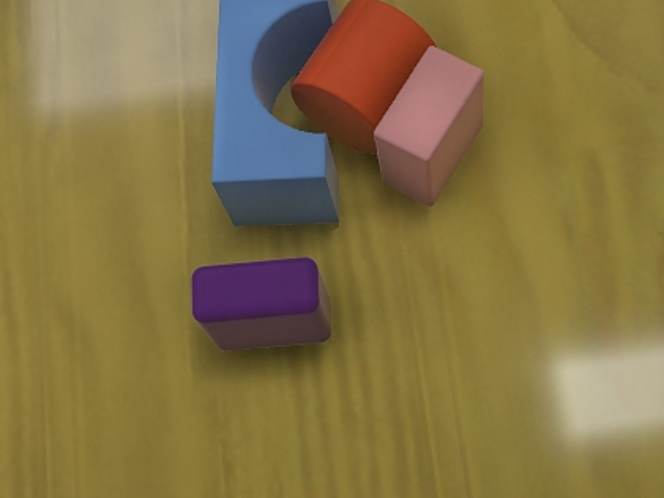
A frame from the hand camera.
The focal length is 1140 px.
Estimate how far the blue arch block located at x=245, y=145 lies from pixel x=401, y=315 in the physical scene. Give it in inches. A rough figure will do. 2 in
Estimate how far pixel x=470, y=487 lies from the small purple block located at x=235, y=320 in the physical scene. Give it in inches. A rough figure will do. 3 in
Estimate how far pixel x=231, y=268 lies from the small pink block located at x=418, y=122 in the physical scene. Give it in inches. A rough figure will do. 2 in
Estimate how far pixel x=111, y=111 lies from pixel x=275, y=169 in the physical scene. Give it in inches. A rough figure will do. 3 in
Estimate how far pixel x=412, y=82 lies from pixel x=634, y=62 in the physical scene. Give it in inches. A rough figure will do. 3 in
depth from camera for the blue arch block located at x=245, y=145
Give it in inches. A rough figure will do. 11 in
